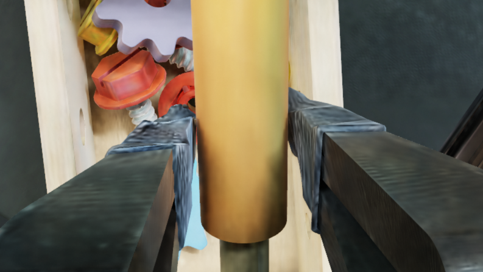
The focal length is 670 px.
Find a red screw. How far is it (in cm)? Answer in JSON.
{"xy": [117, 86], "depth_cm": 28.6}
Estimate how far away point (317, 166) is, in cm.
12.5
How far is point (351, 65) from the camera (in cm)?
33.7
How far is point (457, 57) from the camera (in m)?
0.341
